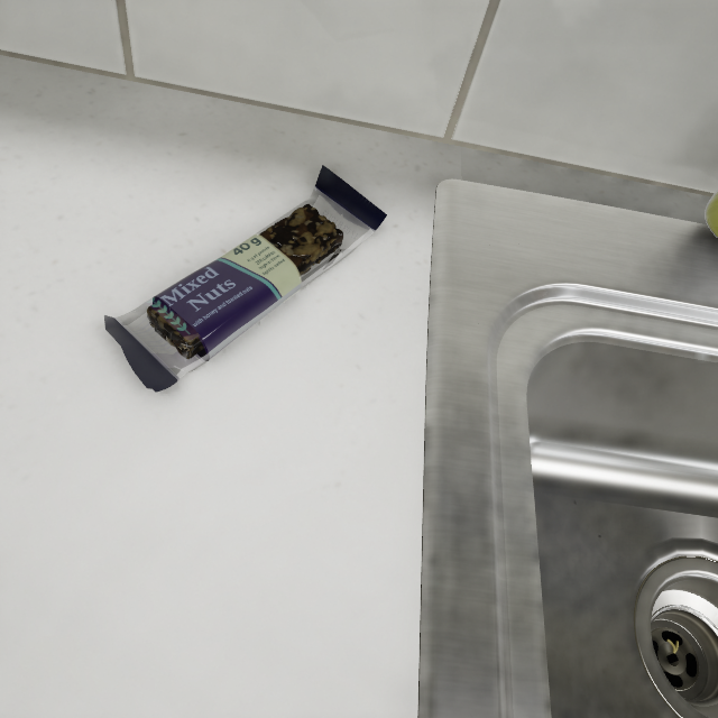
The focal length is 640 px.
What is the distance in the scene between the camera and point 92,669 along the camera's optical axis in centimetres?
22.6

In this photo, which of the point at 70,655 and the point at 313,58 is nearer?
the point at 70,655

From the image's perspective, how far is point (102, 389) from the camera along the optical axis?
0.28m

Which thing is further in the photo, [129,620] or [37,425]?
[37,425]

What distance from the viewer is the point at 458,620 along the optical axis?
0.826 feet

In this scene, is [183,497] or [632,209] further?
[632,209]

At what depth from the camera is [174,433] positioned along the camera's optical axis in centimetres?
27.9

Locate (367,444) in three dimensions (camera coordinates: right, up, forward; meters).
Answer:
(0.004, -0.039, 0.292)

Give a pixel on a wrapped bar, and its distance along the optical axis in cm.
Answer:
[275, 256], 31.9 cm

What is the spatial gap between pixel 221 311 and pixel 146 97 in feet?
0.60

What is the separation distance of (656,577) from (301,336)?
295mm

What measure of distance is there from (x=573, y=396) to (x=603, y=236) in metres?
0.10

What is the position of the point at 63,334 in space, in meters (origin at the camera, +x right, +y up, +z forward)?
(-0.136, 0.011, 0.296)

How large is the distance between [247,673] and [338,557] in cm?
5.5

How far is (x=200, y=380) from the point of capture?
295 mm

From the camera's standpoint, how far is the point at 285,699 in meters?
0.23

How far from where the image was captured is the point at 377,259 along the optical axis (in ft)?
1.17

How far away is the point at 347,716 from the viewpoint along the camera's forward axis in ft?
0.76
